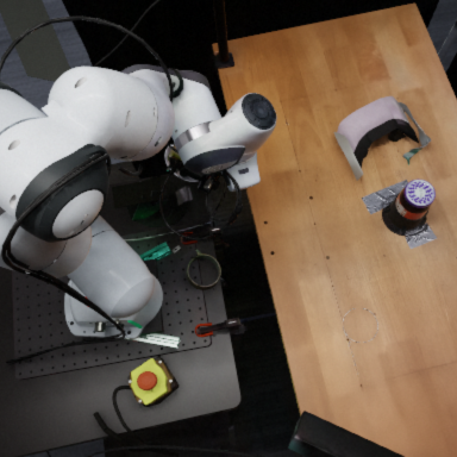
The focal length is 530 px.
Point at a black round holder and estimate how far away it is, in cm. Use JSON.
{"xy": [425, 235], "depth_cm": 127.4}
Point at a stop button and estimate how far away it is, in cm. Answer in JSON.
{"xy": [158, 387], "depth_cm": 114.3}
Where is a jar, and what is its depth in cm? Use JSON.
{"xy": [408, 211], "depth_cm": 118.8}
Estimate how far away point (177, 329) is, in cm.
123.2
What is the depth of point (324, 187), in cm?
133.0
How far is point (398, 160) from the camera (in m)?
1.345
